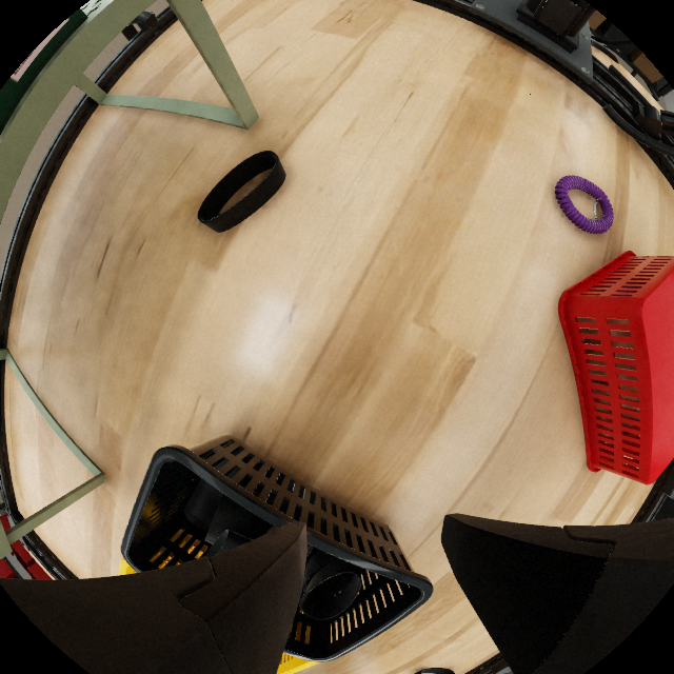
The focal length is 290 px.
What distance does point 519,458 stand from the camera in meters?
0.153

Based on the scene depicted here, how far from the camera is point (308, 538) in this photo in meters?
0.099

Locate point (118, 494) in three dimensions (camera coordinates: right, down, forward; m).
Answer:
(-0.190, 0.137, 0.173)

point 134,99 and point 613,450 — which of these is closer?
point 613,450

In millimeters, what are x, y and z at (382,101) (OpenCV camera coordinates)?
(31, -157, 145)

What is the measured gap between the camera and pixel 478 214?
14.7 cm

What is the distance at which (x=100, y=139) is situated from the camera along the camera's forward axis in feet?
0.517

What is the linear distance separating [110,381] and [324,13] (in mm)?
364

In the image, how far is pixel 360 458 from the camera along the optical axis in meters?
0.158

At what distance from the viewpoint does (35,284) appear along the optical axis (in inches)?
6.64

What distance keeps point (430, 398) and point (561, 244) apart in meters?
0.137

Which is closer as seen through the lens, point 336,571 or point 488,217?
point 336,571

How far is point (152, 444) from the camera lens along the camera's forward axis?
16.6 centimetres

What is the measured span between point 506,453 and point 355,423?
10.2cm

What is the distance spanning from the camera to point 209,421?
162 mm

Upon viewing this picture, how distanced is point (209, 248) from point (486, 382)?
183 millimetres
